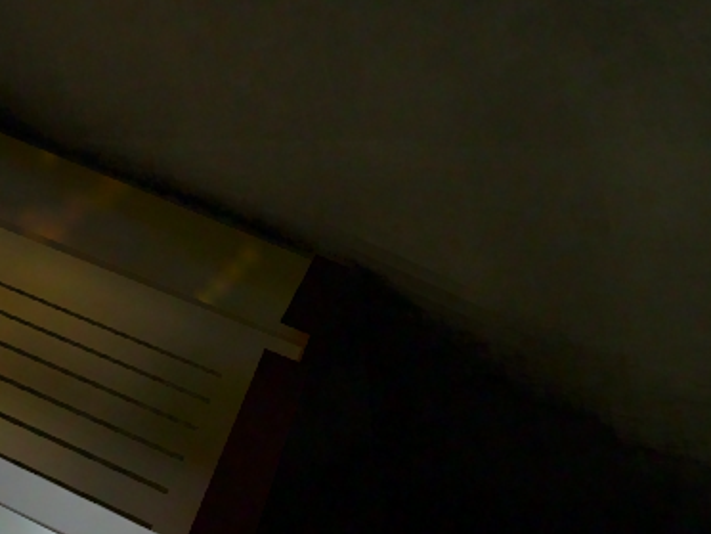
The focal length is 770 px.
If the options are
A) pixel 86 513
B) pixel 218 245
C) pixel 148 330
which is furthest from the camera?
pixel 218 245

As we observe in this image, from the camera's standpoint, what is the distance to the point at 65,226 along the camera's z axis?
0.33 m

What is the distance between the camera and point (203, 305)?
1.040 ft

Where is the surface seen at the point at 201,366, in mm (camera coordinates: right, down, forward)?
(-57, 37, 287)

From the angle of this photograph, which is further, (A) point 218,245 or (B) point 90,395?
(A) point 218,245

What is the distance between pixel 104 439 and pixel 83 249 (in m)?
0.10

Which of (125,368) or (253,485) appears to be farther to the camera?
(125,368)

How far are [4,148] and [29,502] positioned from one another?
271mm

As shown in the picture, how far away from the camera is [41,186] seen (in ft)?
1.17

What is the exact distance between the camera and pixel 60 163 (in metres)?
0.39

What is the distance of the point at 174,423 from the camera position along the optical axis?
264 mm

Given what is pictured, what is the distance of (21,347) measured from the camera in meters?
0.27

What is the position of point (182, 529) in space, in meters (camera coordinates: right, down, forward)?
(-0.053, 0.079, 0.235)

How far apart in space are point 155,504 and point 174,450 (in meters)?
0.02

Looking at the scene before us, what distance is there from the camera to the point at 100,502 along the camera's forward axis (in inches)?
9.18

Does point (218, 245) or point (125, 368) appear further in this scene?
point (218, 245)

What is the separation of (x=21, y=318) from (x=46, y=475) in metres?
0.07

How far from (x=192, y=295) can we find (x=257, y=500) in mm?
99

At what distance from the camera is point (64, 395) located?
0.849ft

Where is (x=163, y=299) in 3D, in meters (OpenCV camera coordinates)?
(-0.077, 0.013, 0.308)

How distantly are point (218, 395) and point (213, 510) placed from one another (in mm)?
48

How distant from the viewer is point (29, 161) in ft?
1.23

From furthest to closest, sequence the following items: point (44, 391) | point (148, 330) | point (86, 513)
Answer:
point (148, 330) > point (44, 391) > point (86, 513)
